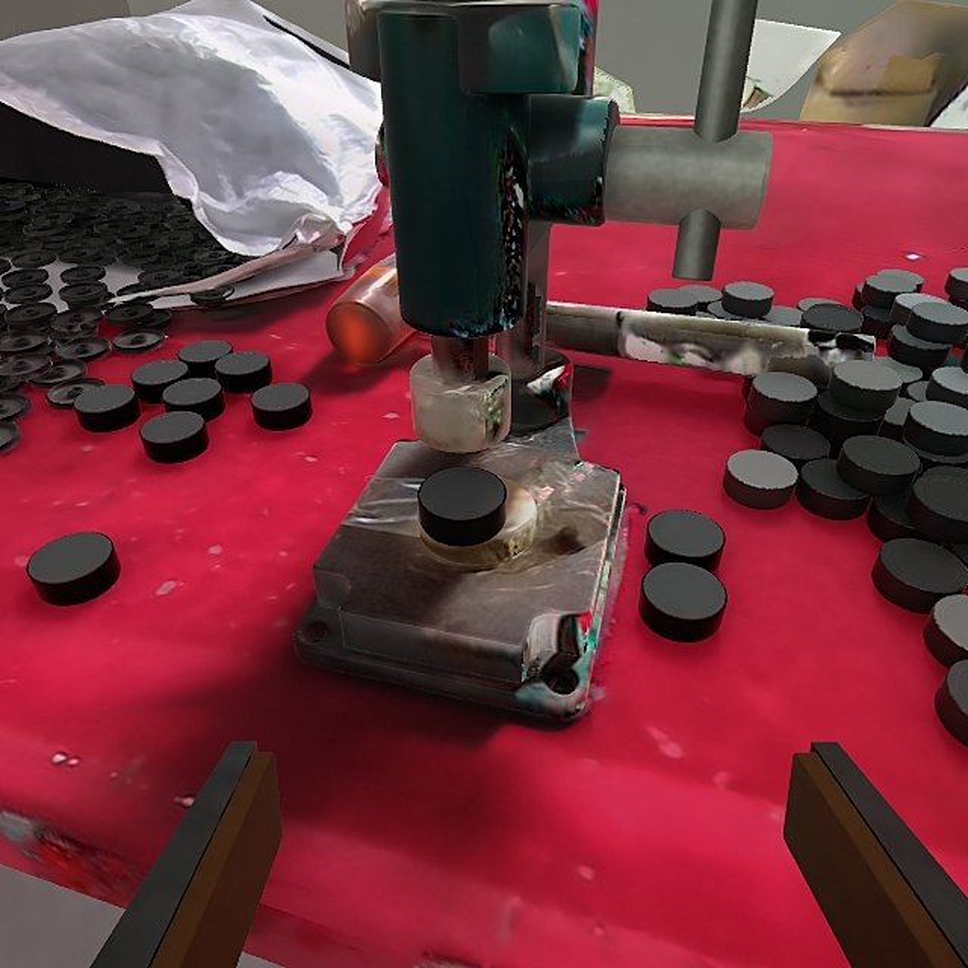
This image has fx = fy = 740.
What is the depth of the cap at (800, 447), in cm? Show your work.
Actual size ≈ 3.3 cm
Opposite edges: (767, 429), (821, 459)
Size in pixels = √((821 − 767)² + (459 − 429)²) = 62 px
Distance from the camera = focal length × actual size ÷ size in pixels = 740 × 3.3 ÷ 62 = 39.4 cm
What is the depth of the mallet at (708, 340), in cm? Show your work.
Actual size ≈ 3.0 cm
Opposite edges: (706, 370), (711, 319)
Size in pixels = √((711 − 706)² + (370 − 319)²) = 51 px
Distance from the camera = focal length × actual size ÷ size in pixels = 740 × 3.0 ÷ 51 = 43.5 cm
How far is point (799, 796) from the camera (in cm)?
10.4
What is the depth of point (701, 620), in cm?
29.1
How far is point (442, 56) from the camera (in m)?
0.198
